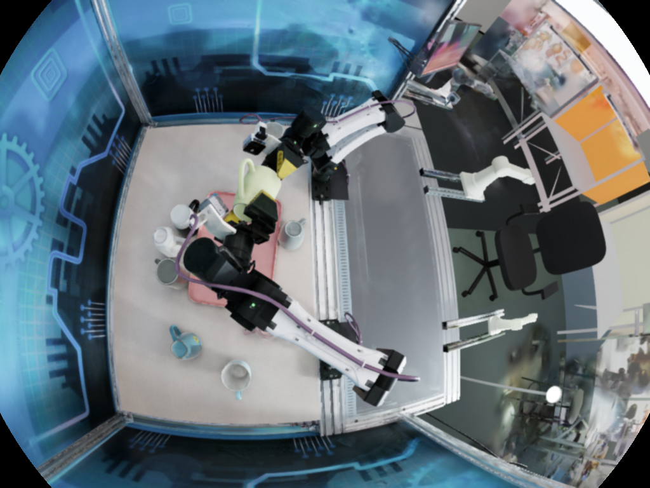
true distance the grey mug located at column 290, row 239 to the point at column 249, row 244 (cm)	30.6
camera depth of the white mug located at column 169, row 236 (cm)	63.7
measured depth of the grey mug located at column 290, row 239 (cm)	73.6
